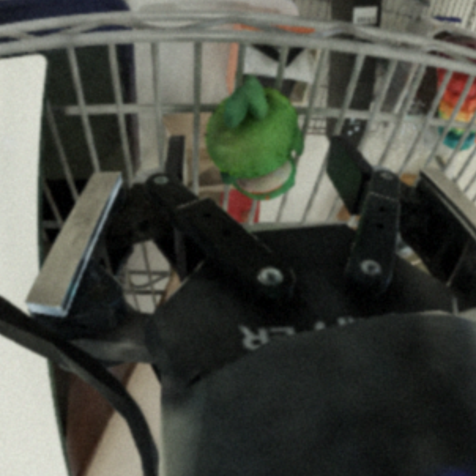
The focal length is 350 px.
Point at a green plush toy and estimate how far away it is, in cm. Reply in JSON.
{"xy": [267, 133], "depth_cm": 15.4}
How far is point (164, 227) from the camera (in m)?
0.125
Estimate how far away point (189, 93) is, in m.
0.657
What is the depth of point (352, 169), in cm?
13.7
